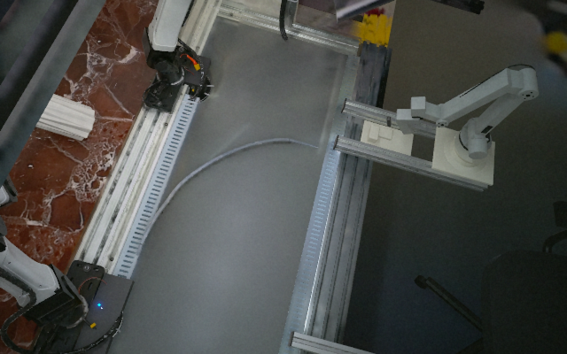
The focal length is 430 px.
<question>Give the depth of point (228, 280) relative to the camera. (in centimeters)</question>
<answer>97.9</answer>
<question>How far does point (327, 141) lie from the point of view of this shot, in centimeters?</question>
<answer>115.4</answer>
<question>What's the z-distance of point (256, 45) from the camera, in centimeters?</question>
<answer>124.6</answer>
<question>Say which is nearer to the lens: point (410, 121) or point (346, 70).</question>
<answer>point (410, 121)</answer>
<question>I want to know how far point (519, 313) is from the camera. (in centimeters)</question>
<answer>132.2</answer>
